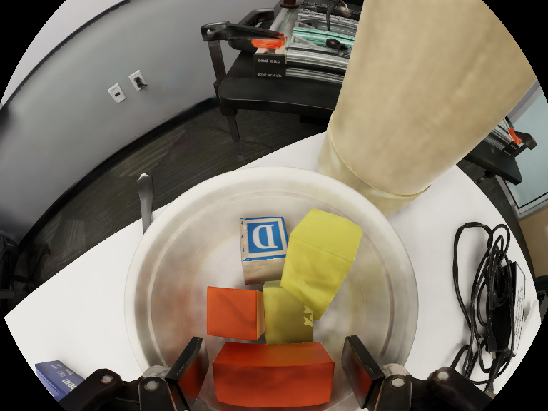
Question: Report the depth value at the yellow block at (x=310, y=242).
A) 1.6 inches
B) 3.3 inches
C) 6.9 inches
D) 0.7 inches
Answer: B) 3.3 inches

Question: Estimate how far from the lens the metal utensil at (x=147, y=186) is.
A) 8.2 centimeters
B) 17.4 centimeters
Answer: B) 17.4 centimeters

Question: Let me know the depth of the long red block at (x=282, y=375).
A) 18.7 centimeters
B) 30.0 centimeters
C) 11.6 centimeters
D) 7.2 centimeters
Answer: D) 7.2 centimeters

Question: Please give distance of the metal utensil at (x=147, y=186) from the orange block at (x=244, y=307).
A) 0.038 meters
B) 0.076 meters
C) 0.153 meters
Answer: C) 0.153 meters

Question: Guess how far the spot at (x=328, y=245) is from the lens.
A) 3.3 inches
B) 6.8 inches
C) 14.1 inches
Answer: A) 3.3 inches

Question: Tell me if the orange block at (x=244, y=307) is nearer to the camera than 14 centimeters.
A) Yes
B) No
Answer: A) Yes

